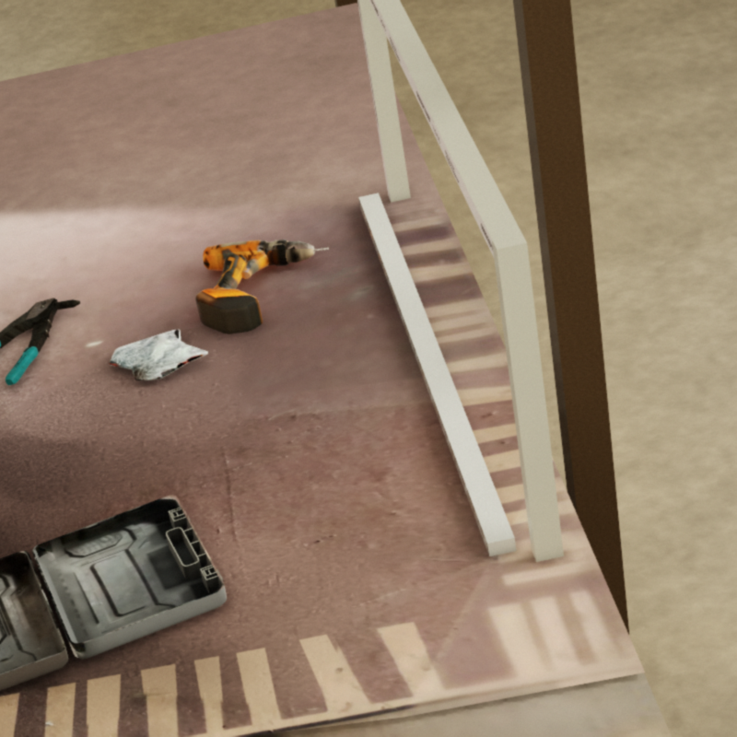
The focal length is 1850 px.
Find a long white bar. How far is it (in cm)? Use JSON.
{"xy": [488, 511], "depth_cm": 270.2}
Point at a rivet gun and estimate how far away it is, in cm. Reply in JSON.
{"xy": [41, 319], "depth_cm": 347.0}
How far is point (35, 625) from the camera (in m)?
2.728
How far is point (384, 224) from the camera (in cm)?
349.3
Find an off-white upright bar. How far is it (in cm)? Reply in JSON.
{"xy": [531, 378], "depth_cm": 246.7}
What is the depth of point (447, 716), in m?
2.414
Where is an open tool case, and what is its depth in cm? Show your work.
Location: (85, 569)
Opposite edges: (53, 605), (204, 546)
Size in the image = sqrt((204 - 53)^2 + (605 - 546)^2) = 162 px
True size: about 24.2 cm
Distance = focal length * true size / size in the image = 1850 * 24.2 / 162 = 276.4 cm
